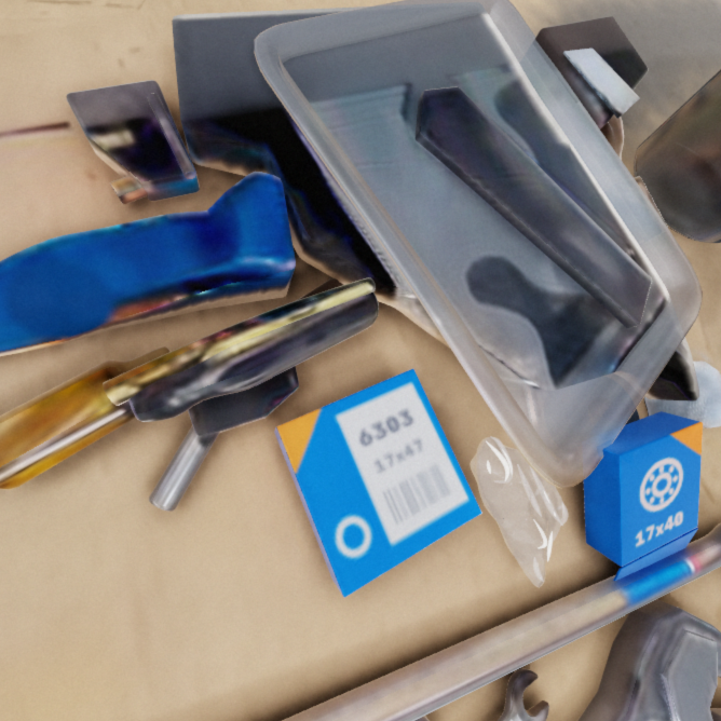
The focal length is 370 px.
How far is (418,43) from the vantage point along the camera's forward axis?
158 mm

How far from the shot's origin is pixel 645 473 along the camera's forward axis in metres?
0.126

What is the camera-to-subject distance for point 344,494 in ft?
0.355

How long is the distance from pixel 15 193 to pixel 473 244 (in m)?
0.165

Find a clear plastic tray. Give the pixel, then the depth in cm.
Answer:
(542,426), 13.2 cm

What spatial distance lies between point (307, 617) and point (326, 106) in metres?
0.174

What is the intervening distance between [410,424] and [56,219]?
0.141 m

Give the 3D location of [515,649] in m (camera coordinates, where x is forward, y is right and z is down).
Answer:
(0.114, 0.044, 0.083)

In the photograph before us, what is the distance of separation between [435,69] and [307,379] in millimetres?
146

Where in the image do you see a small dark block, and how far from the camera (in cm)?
[119,138], 12.2 cm

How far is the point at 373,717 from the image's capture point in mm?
100

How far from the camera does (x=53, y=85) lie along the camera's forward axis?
5.27 inches

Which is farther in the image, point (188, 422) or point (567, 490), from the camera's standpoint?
point (567, 490)

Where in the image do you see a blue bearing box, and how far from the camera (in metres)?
(375, 481), 0.111 metres

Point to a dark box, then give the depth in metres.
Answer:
[599, 75], 0.169 metres

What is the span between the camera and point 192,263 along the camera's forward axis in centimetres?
11.0

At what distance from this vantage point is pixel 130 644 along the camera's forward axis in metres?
0.100

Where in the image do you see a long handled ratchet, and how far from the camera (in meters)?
(432,688), 0.105 meters

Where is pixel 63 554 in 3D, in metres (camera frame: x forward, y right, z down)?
(0.100, -0.083, 0.054)

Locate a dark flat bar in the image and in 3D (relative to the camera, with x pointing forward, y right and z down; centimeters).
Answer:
(555,213), at (14.7, 7.6, -5.8)

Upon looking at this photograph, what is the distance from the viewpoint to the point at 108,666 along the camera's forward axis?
9.8 cm
